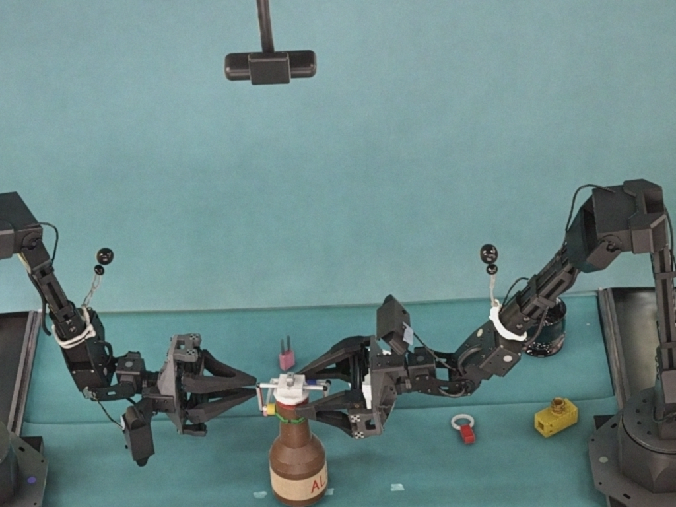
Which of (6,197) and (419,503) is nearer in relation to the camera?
(6,197)

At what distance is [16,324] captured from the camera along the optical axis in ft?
9.193

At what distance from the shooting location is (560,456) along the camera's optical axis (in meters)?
2.520

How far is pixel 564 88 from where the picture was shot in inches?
101.01

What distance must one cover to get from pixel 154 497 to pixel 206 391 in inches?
7.05

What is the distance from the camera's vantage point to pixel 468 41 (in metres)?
2.517

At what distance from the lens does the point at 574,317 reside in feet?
8.994

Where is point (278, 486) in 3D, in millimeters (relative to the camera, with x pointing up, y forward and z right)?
(-312, 2456, -79)

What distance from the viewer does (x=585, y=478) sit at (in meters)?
2.486

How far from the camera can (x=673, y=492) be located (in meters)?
2.410

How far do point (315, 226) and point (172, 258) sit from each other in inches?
8.81

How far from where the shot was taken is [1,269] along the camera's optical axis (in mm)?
2769

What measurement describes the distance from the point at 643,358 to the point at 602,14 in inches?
20.42

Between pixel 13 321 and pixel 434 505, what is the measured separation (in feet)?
2.471

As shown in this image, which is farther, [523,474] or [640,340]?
[640,340]

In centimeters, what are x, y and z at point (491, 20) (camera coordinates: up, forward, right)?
(31.7, 249.5, 20.9)

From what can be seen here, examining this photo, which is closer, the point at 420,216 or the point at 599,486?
the point at 599,486
